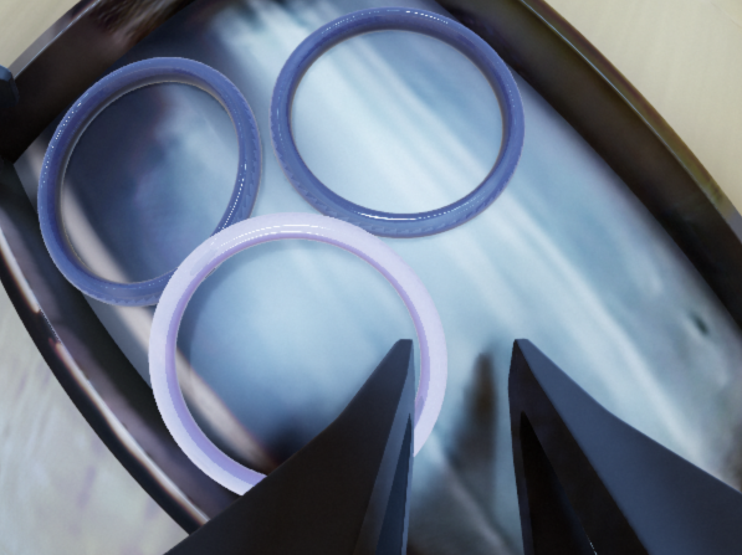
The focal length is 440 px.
**Question:** Relative to the gripper, how far over to the left or right is the lavender bangle bracelet @ x=424, y=312?
**Answer:** Left: 0.3 inches

**Question:** Relative to the gripper, how far over to the left or right is the dark slate-blue bangle @ x=246, y=132?
A. right: 2.1 inches B. left: 2.1 inches
**Answer:** B. left: 2.1 inches

**Question:** Relative to the gripper, how far over to the left or right is pixel x=336, y=87?
A. left: 1.3 inches B. right: 1.3 inches
**Answer:** A. left: 1.3 inches

